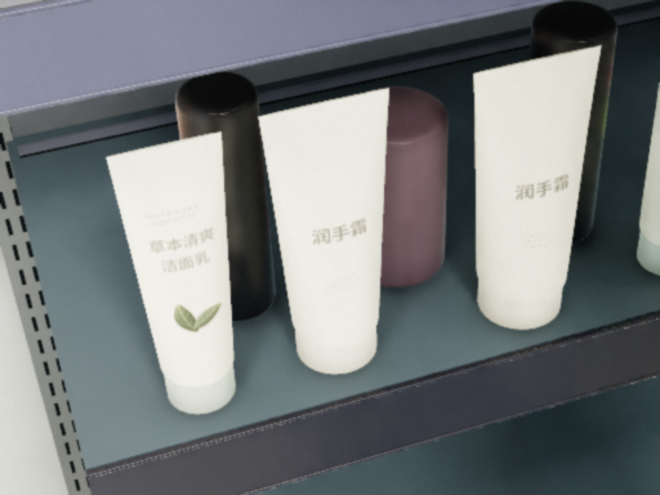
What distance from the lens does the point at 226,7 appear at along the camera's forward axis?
49.9 centimetres

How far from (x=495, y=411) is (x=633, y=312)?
10.2 cm

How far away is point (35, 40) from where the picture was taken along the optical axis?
18.96 inches

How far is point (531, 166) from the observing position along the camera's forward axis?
0.65m

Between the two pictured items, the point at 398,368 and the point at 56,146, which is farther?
the point at 56,146

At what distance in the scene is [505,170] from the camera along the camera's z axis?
0.65 metres

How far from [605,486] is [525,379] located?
321mm

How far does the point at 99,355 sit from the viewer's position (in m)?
0.72

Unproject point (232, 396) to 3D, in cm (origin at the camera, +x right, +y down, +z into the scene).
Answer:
(-5.4, 8.3, 68.7)

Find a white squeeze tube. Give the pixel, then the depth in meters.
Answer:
(516, 164), 0.652 meters

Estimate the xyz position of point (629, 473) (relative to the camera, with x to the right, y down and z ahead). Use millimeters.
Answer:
(243, 183, 999)

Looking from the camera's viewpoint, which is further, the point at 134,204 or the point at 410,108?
the point at 410,108

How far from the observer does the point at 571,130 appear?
0.65 m

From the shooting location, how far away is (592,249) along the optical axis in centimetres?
77.2

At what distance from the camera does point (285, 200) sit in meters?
0.63

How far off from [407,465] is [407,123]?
40.8 centimetres

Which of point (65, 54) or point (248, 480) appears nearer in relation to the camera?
point (65, 54)

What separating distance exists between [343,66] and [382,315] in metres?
0.28
